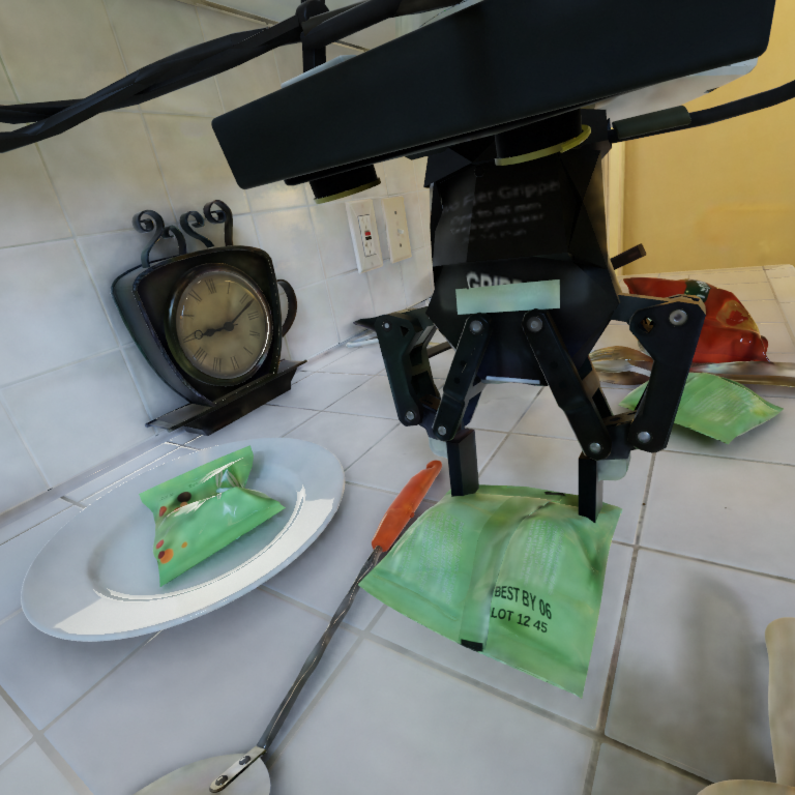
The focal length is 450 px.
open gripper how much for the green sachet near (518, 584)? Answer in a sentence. In reality, the green sachet near (518, 584) is 82 millimetres wide.
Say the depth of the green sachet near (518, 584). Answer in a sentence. The green sachet near (518, 584) lies at roughly 171 millimetres from the camera.
